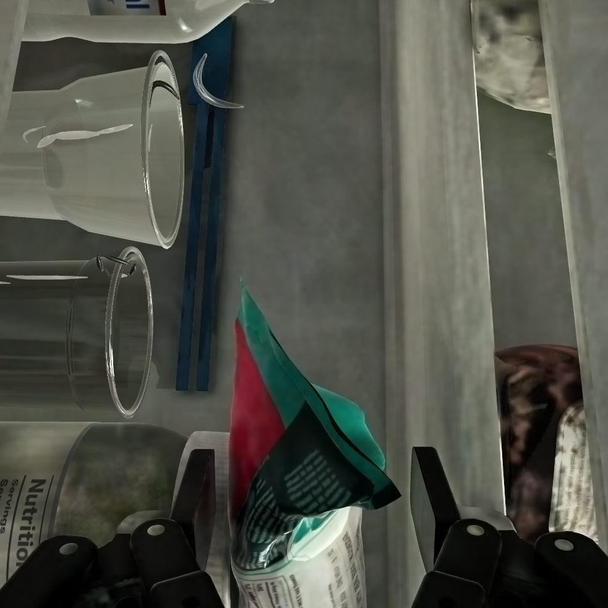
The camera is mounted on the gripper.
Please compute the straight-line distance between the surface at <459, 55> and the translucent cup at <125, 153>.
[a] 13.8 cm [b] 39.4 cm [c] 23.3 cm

[a] 13.8 cm

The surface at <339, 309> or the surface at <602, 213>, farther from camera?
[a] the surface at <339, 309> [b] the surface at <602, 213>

[a] the surface at <339, 309>

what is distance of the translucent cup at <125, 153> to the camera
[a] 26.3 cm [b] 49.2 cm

[a] 26.3 cm

